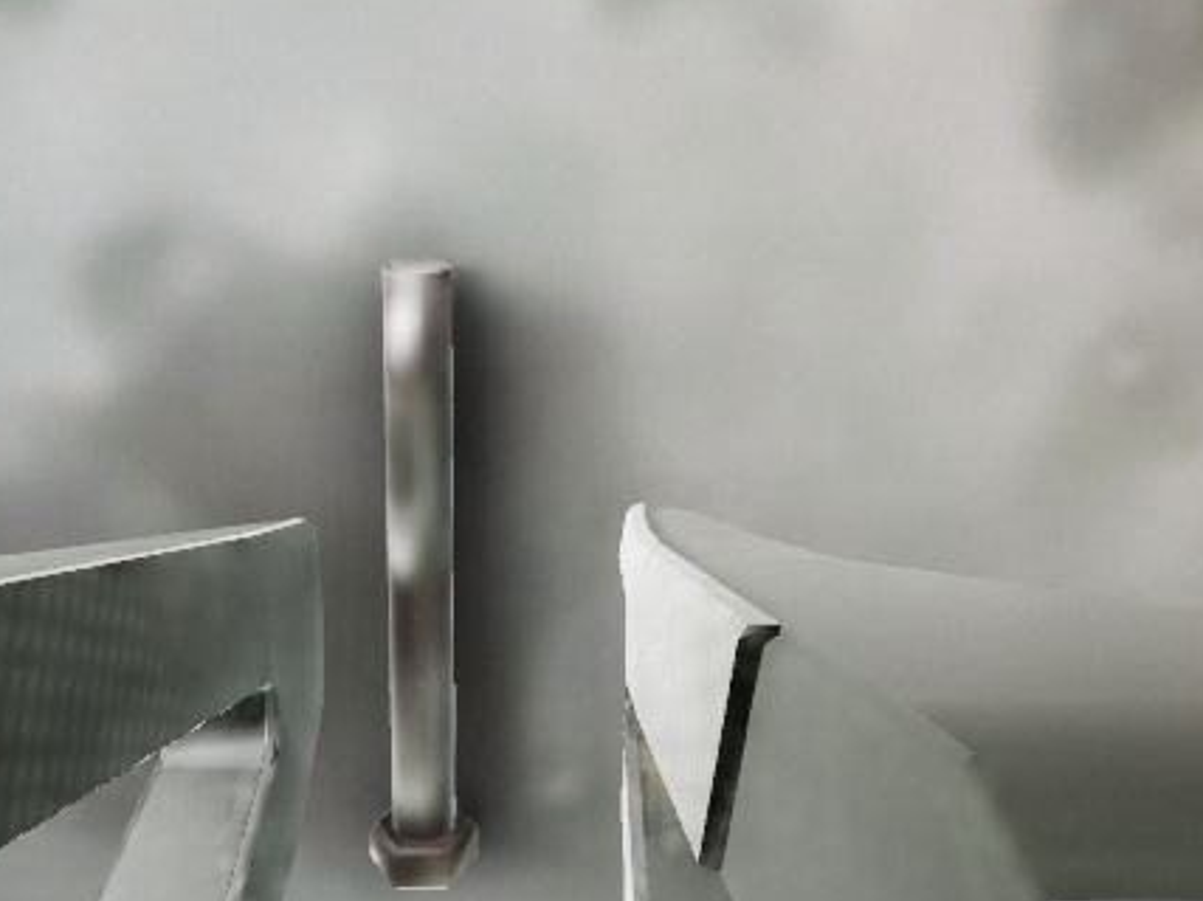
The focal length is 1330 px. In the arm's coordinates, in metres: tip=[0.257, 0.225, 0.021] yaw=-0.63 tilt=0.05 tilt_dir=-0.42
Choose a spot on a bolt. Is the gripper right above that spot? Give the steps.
Bolt: pixel (421, 829)
Where the gripper would land: (480, 506)
Offset right in the picture ≈ -0.006 m
Offset up in the picture ≈ -0.026 m
Picture right, in the arm's axes = (cos(yaw), sin(yaw)) = (cos(-0.63), sin(-0.63)) = (0.808, -0.589)
Picture up, in the arm's axes = (-sin(yaw), cos(yaw)) = (0.589, 0.808)
Move = offset right × picture right + offset up × picture up = -0.006 × (0.808, -0.589) + (-0.026) × (0.589, 0.808) = (-0.020, -0.017) m
Goal = tip + move = (0.257, 0.225) + (-0.020, -0.017) = (0.237, 0.208) m
Distance to move = √((-0.020)² + (-0.017)²) = 0.026 m
Lined up (within 0.02 m)? 0.026 ≥ 0.02, so no
